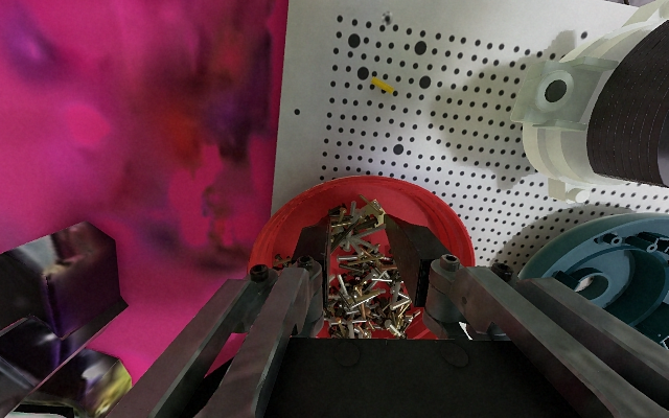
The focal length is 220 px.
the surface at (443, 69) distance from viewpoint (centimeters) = 12
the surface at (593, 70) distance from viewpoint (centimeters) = 8
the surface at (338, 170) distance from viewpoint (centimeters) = 13
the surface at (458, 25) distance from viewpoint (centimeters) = 11
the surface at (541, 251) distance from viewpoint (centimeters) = 14
